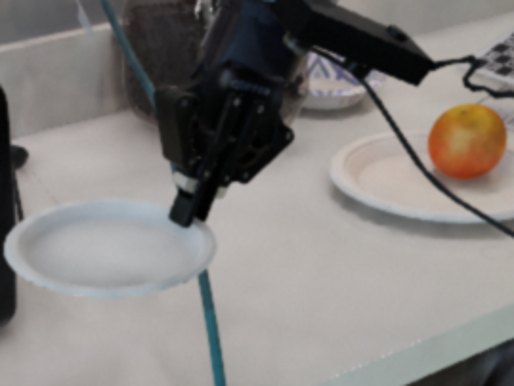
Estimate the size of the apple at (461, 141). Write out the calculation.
Actual size: about 7.6 cm
Edge pixels: (428, 141), (506, 141)
Size in the image = 506 - 428 = 78 px
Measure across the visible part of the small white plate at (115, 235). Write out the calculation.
Actual size: about 15.6 cm
Edge pixels: (3, 247), (217, 247)
Size in the image = 217 - 3 = 214 px
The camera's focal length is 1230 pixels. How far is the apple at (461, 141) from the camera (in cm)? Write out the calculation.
Distance from the camera = focal length * actual size / size in the image = 1230 * 7.6 / 78 = 119.8 cm
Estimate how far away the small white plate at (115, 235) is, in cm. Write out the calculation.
Distance from the camera = focal length * actual size / size in the image = 1230 * 15.6 / 214 = 89.7 cm
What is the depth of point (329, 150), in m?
1.36
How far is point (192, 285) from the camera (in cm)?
109.7
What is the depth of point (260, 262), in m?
1.13
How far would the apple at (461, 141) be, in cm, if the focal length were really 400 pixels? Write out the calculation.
Distance from the camera = focal length * actual size / size in the image = 400 * 7.6 / 78 = 39.0 cm
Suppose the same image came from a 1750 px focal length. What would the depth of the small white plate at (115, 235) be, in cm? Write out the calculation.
Distance from the camera = focal length * actual size / size in the image = 1750 * 15.6 / 214 = 127.6 cm
